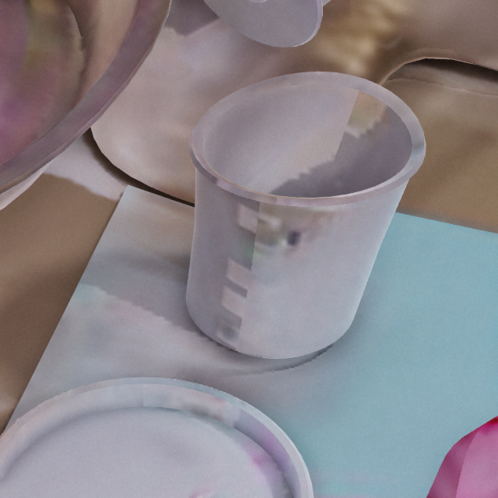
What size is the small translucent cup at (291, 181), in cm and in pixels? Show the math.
Actual size ≈ 6.5 cm
Endpoints: (220, 343), (340, 73)
Apparent size = √((340 - 220)² + (343 - 73)²) = 295 px
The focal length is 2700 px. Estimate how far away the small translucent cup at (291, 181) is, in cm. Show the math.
Depth = focal length · actual size / apparent size = 2700 · 6.5 / 295 = 59.5 cm
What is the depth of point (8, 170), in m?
0.58
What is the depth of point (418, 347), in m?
0.60
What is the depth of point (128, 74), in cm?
60.7
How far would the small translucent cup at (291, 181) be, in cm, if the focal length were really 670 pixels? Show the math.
Depth = focal length · actual size / apparent size = 670 · 6.5 / 295 = 14.8 cm
